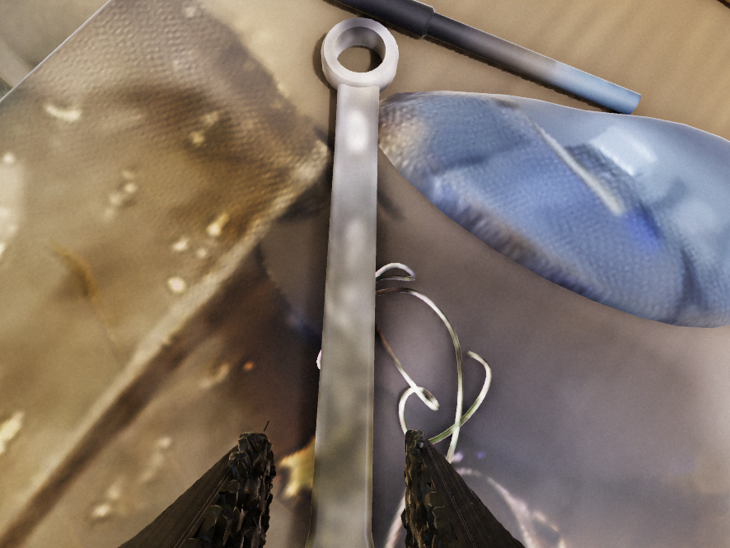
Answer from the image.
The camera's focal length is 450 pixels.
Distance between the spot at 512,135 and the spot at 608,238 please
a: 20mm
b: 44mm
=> b: 44mm
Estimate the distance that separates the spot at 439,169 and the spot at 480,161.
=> 13mm
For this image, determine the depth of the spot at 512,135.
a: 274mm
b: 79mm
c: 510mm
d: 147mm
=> d: 147mm
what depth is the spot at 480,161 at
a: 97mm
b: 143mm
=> b: 143mm
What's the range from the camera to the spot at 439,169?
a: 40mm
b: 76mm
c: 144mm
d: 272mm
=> c: 144mm
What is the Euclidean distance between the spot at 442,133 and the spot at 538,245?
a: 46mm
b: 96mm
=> a: 46mm
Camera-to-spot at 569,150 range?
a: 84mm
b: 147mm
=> b: 147mm
